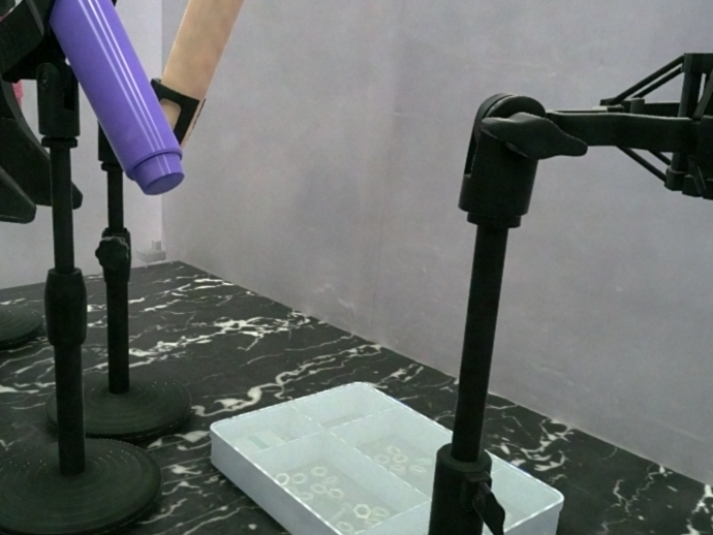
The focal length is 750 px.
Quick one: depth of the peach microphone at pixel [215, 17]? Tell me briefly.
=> It's roughly 496mm from the lens.
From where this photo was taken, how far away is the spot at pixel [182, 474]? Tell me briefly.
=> The depth is 514mm.
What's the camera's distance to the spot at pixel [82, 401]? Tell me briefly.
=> Close to 460mm.
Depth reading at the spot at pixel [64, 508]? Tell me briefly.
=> Looks like 442mm.
